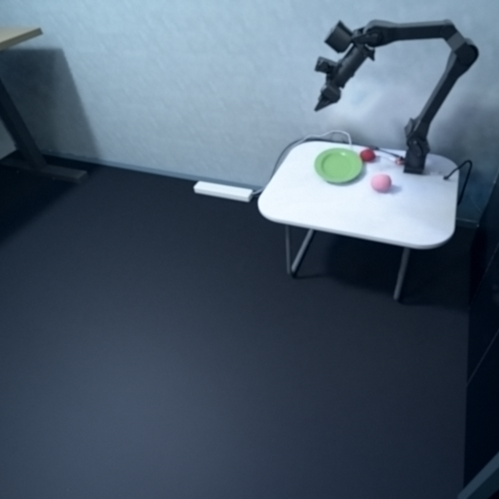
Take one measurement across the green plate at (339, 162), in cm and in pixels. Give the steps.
True size ≈ 16.9 cm
Edges: (313, 165), (362, 165)
Size in the image = 362 − 313 = 49 px
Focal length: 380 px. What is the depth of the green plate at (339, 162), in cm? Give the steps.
Depth = focal length × true size / size in the image = 380 × 16.9 / 49 = 131.1 cm
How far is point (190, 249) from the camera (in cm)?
160.5
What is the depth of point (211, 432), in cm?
104.8
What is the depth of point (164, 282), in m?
1.478
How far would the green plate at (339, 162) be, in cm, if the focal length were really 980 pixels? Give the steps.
Depth = focal length × true size / size in the image = 980 × 16.9 / 49 = 338.0 cm
